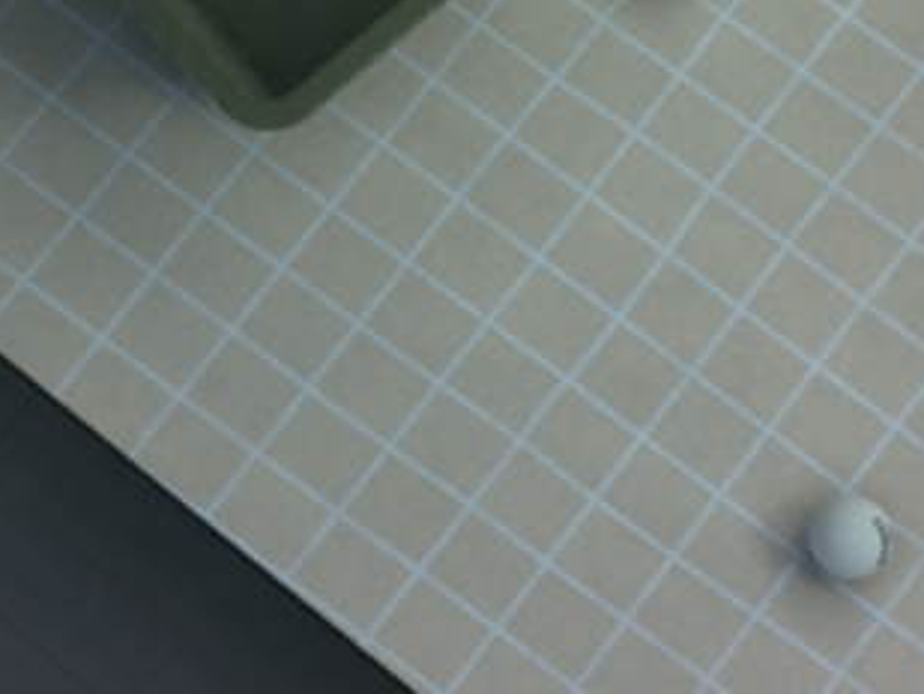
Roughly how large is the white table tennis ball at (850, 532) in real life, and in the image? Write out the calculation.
Actual span: about 3.9 cm
Endpoints: (850, 496), (850, 577)
Span in the image = 577 - 496 = 81 px
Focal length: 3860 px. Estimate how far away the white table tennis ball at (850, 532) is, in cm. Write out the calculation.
Distance = focal length * actual span / span in the image = 3860 * 3.9 / 81 = 185.9 cm
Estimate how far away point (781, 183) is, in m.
1.96
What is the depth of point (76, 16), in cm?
198.6
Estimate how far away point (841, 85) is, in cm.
197.7
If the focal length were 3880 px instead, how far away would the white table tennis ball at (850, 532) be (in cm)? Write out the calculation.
Distance = focal length * actual span / span in the image = 3880 * 3.9 / 81 = 186.8 cm
